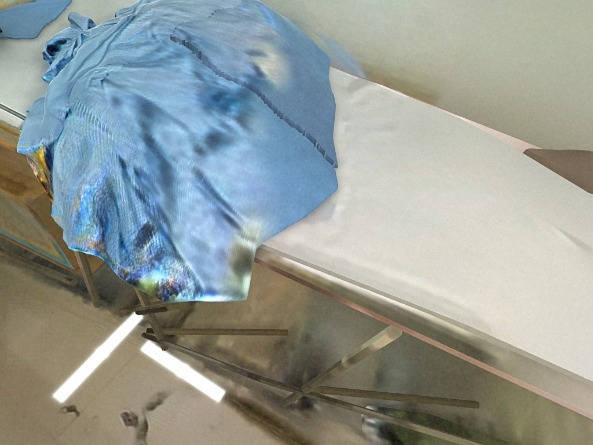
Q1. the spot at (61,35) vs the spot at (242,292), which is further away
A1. spot at (61,35)

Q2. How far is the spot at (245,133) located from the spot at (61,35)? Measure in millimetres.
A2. 526

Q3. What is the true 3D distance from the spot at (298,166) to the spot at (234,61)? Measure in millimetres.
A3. 303

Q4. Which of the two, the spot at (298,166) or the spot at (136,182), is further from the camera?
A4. spot at (298,166)

